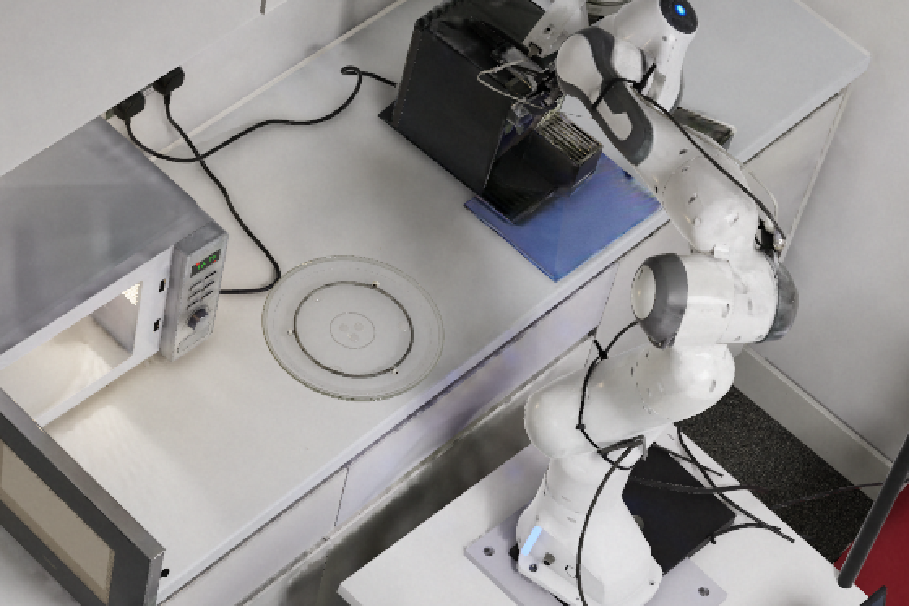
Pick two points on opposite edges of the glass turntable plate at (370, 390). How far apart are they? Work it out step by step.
Actual size: about 26.6 cm
Edges: (262, 328), (443, 328)
Apparent size = 443 - 262 = 181 px
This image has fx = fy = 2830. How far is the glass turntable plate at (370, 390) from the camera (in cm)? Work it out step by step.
Distance from the camera = focal length * actual size / apparent size = 2830 * 26.6 / 181 = 415.9 cm
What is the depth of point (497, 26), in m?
4.253
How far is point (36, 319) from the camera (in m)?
3.741
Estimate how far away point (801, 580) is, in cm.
417.5
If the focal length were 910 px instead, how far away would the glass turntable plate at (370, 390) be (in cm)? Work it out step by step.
Distance from the camera = focal length * actual size / apparent size = 910 * 26.6 / 181 = 133.7 cm
